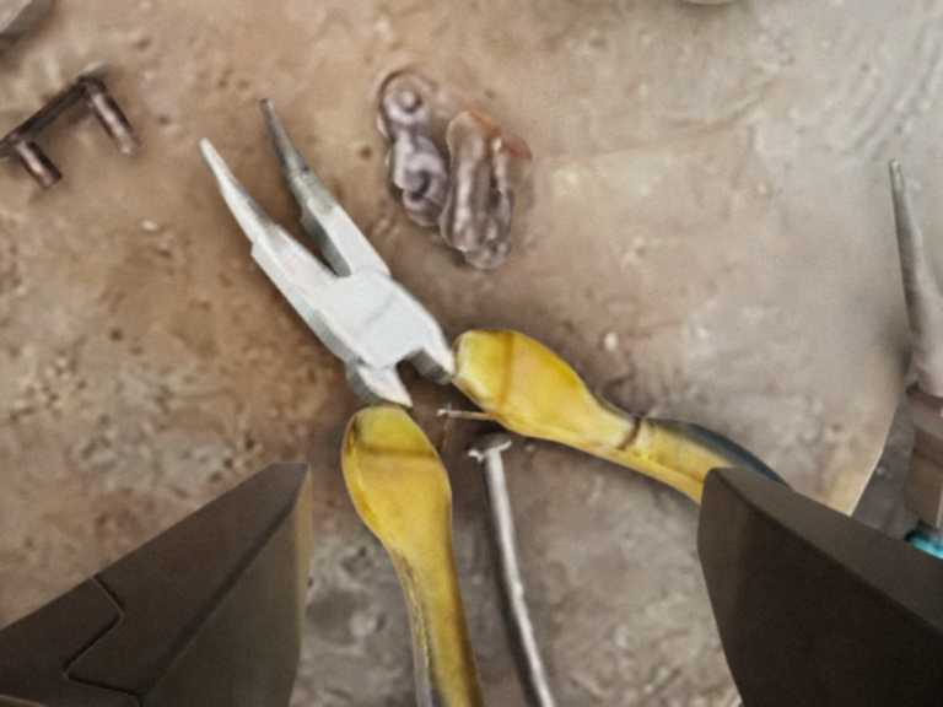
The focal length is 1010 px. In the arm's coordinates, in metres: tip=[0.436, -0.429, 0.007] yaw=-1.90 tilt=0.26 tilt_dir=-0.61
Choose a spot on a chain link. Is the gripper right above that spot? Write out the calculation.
Chain link: pixel (473, 147)
Going straight down, the gripper lands at: (453, 426)
Gap right in the picture ≈ 0.002 m
Gap up in the picture ≈ 0.044 m
Picture right, in the arm's axes = (cos(yaw), sin(yaw)) = (cos(-1.90), sin(-1.90)) = (-0.323, -0.946)
Picture up, in the arm's axes = (-sin(yaw), cos(yaw)) = (0.946, -0.323)
Move = gap right × picture right + gap up × picture up = 0.002 × (-0.323, -0.946) + 0.044 × (0.946, -0.323) = (0.041, -0.016) m
New position = tip + move = (0.436, -0.429) + (0.041, -0.016) = (0.477, -0.445) m
Length of the move = √(0.041² + (-0.016)²) = 0.044 m
Lined up (within 0.02 m)? 0.044 ≥ 0.02, so no
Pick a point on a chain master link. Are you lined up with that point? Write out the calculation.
Chain master link: pixel (104, 103)
Going straight down, the gripper lands at: (453, 426)
Gap right in the picture ≈ -0.053 m
Gap up in the picture ≈ 0.049 m
Picture right, in the arm's axes = (cos(yaw), sin(yaw)) = (cos(-1.90), sin(-1.90)) = (-0.323, -0.946)
Picture up, in the arm's axes = (-sin(yaw), cos(yaw)) = (0.946, -0.323)
Move = gap right × picture right + gap up × picture up = -0.053 × (-0.323, -0.946) + 0.049 × (0.946, -0.323) = (0.063, 0.034) m
New position = tip + move = (0.436, -0.429) + (0.063, 0.034) = (0.499, -0.395) m
Length of the move = √(0.063² + 0.034²) = 0.072 m
Lined up (within 0.02 m)? 0.072 ≥ 0.02, so no
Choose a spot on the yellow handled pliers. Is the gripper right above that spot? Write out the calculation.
Yellow handled pliers: pixel (388, 502)
Going straight down, the gripper lands at: (453, 426)
Gap right in the picture ≈ -0.011 m
Gap up in the picture ≈ -0.007 m
Picture right, in the arm's axes = (cos(yaw), sin(yaw)) = (cos(-1.90), sin(-1.90)) = (-0.323, -0.946)
Picture up, in the arm's axes = (-sin(yaw), cos(yaw)) = (0.946, -0.323)
Move = gap right × picture right + gap up × picture up = -0.011 × (-0.323, -0.946) + (-0.007) × (0.946, -0.323) = (-0.003, 0.013) m
New position = tip + move = (0.436, -0.429) + (-0.003, 0.013) = (0.433, -0.416) m
Length of the move = √((-0.003)² + 0.013²) = 0.013 m
Lined up (within 0.02 m)? 0.013 < 0.02, so yes
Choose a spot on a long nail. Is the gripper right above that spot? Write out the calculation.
Long nail: pixel (521, 624)
Going straight down, the gripper lands at: (453, 426)
Gap right in the picture ≈ 0.012 m
Gap up in the picture ≈ -0.032 m
Picture right, in the arm's axes = (cos(yaw), sin(yaw)) = (cos(-1.90), sin(-1.90)) = (-0.323, -0.946)
Picture up, in the arm's axes = (-sin(yaw), cos(yaw)) = (0.946, -0.323)
Move = gap right × picture right + gap up × picture up = 0.012 × (-0.323, -0.946) + (-0.032) × (0.946, -0.323) = (-0.034, -0.001) m
New position = tip + move = (0.436, -0.429) + (-0.034, -0.001) = (0.402, -0.430) m
Length of the move = √((-0.034)² + (-0.001)²) = 0.034 m
Lined up (within 0.02 m)? 0.034 ≥ 0.02, so no
